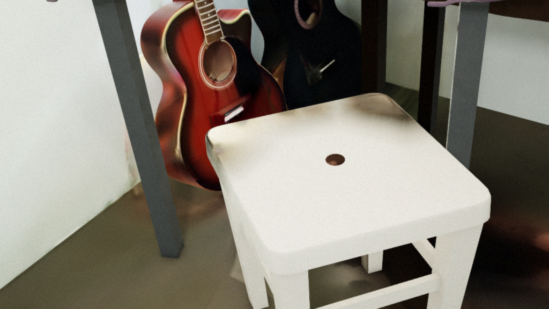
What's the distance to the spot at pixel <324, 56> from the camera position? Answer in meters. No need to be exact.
1.82 m.
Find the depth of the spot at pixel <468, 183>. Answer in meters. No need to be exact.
0.95 m.
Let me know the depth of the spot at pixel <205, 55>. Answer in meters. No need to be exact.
1.60 m.
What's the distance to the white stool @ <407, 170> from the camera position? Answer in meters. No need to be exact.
0.99 m.
